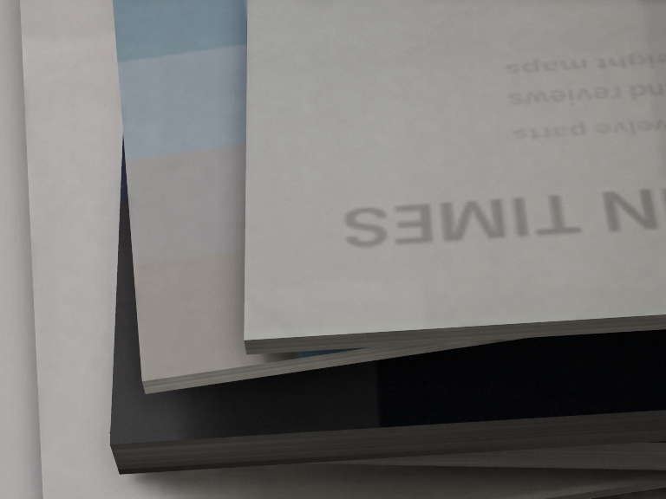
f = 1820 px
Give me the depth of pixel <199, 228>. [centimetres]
42.3
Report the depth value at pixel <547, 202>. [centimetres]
40.6
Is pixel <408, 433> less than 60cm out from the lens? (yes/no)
Yes.
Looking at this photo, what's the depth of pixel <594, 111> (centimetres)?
42.4
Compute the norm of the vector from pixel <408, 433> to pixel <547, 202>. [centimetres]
6.2
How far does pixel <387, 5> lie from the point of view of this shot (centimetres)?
45.4
